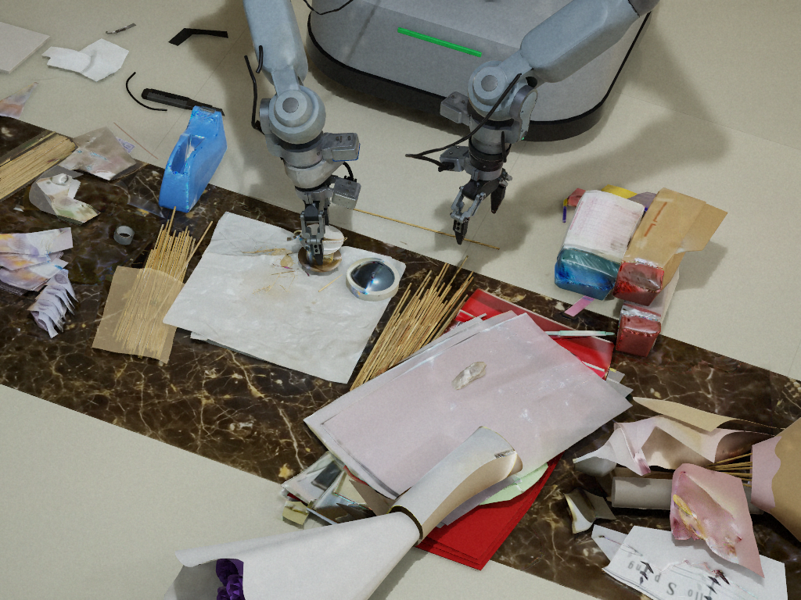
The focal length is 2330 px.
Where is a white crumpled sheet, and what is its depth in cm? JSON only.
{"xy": [299, 327], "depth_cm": 392.2}
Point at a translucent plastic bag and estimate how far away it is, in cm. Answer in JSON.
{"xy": [120, 160], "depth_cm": 416.7}
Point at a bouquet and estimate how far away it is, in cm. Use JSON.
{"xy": [339, 565], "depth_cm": 339.2}
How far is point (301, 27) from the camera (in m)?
4.525
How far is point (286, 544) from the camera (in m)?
3.382
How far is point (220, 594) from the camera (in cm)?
341.1
